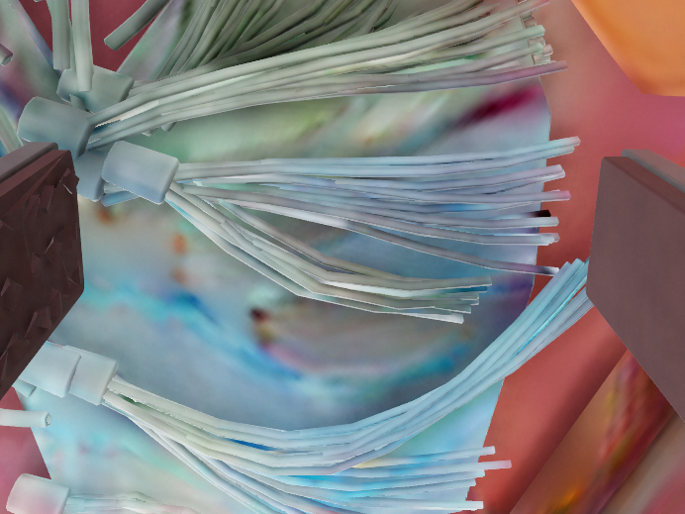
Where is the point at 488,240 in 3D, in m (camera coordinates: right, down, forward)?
(0.025, -0.003, 0.129)

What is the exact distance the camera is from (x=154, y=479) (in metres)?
0.151

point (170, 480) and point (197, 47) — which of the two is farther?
point (170, 480)

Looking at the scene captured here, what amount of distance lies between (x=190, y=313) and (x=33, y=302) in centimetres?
5.5

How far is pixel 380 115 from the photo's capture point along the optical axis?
0.413 ft

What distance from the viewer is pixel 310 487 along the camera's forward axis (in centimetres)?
14.9

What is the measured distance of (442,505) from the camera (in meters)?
0.150

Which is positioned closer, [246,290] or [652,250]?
[652,250]

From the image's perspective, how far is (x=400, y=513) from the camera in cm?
15.4

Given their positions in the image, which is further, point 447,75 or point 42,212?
point 447,75

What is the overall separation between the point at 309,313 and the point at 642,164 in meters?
0.067

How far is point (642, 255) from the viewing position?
0.273 feet

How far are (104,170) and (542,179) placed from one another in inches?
2.82

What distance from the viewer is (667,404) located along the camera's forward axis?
0.126 meters

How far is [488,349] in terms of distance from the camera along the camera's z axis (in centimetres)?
13.4

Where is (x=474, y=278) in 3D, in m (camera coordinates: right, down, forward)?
(0.022, 0.004, 0.127)

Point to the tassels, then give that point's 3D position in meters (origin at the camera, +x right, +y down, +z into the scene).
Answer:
(231, 341), at (-0.020, 0.015, 0.140)
